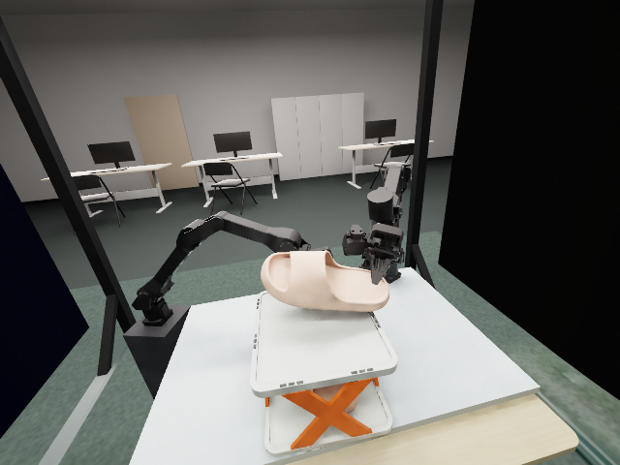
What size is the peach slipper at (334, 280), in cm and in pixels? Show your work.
True size ≈ 25.5 cm
Edge pixels: (260, 276), (387, 284)
Size in pixels = √((387 - 260)² + (284 - 276)²) = 127 px
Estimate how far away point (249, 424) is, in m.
0.497
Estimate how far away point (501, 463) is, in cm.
42.8
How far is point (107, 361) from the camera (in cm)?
136.3
